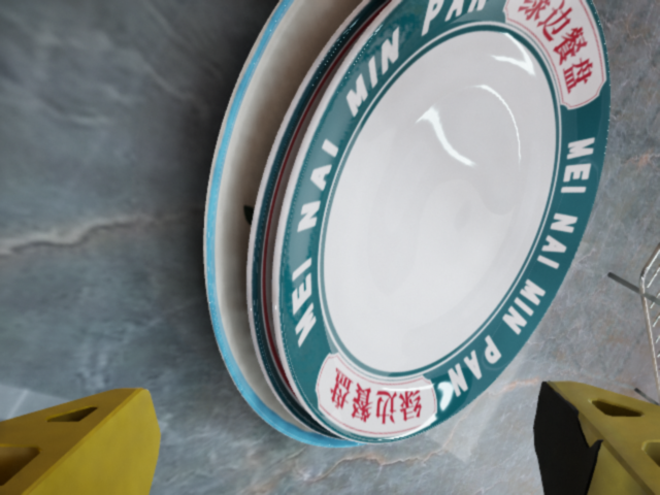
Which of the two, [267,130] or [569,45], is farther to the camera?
[569,45]

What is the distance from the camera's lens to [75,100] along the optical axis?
0.439ft

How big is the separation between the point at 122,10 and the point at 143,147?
33 millimetres

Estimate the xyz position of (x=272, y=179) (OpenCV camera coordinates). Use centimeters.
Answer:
(-1.5, -1.7, 14.4)

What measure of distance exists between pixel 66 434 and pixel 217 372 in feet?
0.386

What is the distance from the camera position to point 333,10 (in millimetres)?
158

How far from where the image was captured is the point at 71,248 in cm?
14.5

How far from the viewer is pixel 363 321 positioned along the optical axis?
0.199m

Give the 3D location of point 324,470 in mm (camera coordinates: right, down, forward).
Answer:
(-3, 101, 255)

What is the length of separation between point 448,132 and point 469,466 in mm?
252

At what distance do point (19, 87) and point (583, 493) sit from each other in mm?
134

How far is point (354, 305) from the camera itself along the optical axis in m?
0.193

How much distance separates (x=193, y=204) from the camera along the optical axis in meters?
0.164

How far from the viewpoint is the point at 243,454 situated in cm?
21.6

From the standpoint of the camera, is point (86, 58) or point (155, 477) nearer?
point (86, 58)

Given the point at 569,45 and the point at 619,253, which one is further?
the point at 619,253

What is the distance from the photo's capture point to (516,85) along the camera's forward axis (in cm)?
21.1
